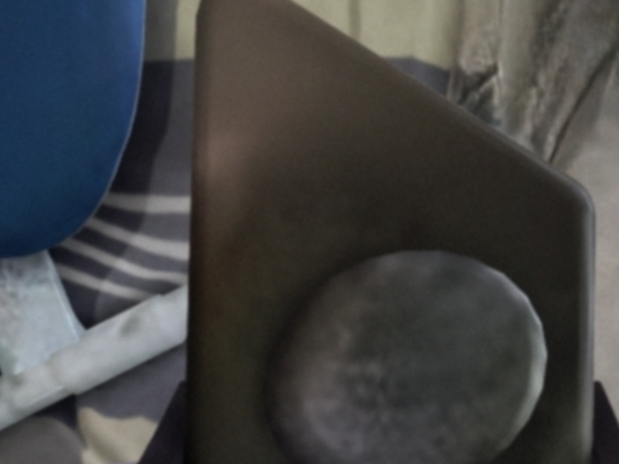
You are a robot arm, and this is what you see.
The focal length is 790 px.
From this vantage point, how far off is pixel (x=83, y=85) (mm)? Around 307 millimetres
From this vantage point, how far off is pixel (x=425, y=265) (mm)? Around 145 millimetres
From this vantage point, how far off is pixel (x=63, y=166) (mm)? Around 304 millimetres
